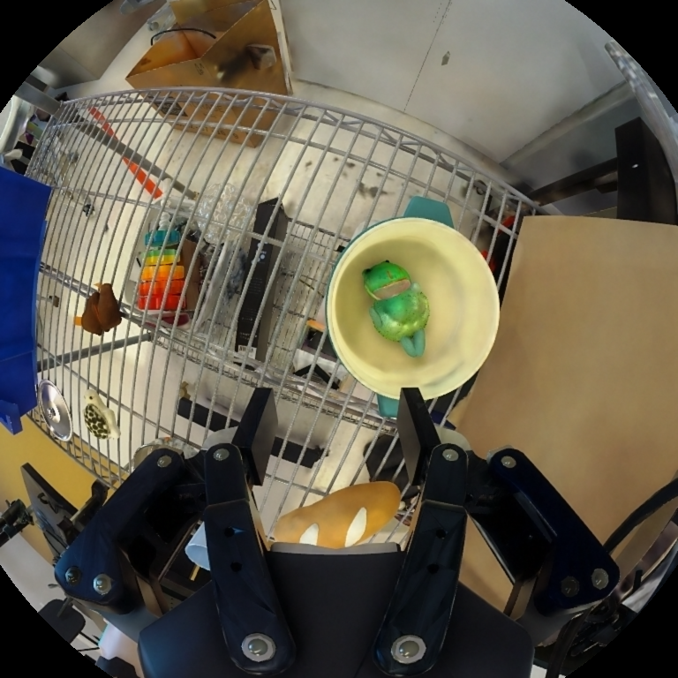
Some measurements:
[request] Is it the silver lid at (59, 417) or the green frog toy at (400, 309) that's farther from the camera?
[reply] The silver lid
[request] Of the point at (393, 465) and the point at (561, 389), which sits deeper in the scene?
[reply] The point at (393, 465)
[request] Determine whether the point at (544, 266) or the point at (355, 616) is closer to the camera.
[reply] The point at (355, 616)
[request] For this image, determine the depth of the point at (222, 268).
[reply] 75.2 cm
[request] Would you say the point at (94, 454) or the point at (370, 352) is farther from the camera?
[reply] The point at (94, 454)
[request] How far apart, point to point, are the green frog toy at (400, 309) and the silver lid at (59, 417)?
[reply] 46.7 cm
